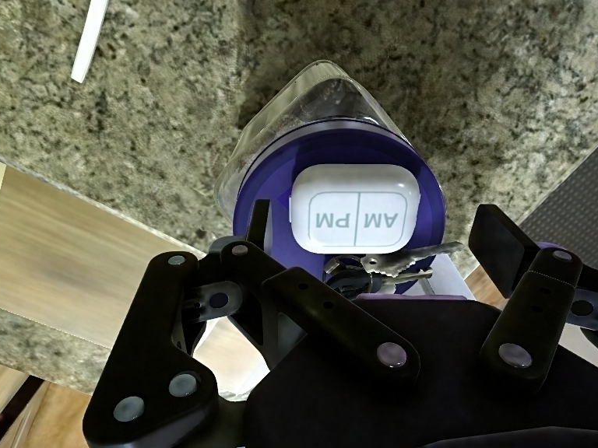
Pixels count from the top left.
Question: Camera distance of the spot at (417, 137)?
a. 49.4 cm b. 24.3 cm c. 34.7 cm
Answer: c. 34.7 cm

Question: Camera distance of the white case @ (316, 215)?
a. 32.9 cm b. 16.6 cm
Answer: b. 16.6 cm

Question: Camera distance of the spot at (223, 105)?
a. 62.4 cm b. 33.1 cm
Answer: b. 33.1 cm

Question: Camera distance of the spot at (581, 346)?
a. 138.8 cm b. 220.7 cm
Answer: a. 138.8 cm

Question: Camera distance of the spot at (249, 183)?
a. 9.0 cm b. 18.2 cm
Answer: b. 18.2 cm

